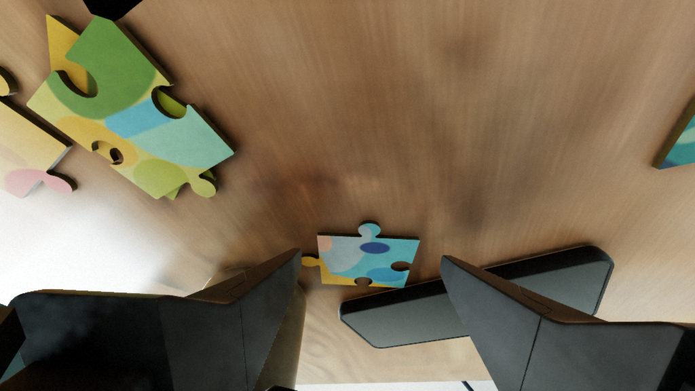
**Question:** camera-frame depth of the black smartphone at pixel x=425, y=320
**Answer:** I'd estimate 6.2 inches.

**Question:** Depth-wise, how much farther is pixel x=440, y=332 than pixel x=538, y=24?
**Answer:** It's 4.2 inches deeper.

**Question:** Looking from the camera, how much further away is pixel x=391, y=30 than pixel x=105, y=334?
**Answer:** That's about 1.0 inches.

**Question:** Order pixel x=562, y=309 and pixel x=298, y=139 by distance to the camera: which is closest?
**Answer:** It's pixel x=562, y=309.

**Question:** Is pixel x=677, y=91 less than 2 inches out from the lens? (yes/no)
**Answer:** No.

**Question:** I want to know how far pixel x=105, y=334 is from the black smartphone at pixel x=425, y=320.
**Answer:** 6.8 inches

